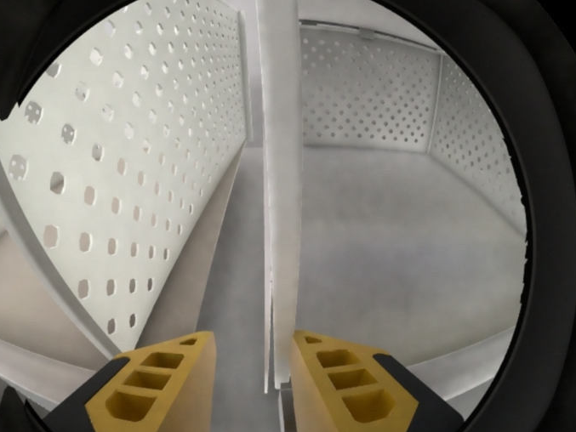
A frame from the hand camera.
Prompt: right shift needed to reach the basket seen at (413,289)? Reply YES or NO.
Response: YES

Prompt: From the TCP, which is closer: the point at (381,202) or the point at (81,59)?
Response: The point at (81,59) is nearer.

Prompt: The basket seen at (413,289): still ahead of the fingertips after they advance 7 cm in the direction they face? Reply YES or NO.
Response: NO

Prompt: Which way in the onboard image, up or down, gets the tool pointing at the point at (317,156)?
Response: Up, toward the point at (317,156).

Prompt: Estimate how much forward motion is left before the fingertips draw level with the point at (317,156).
Response: Approximately 31.9 cm.

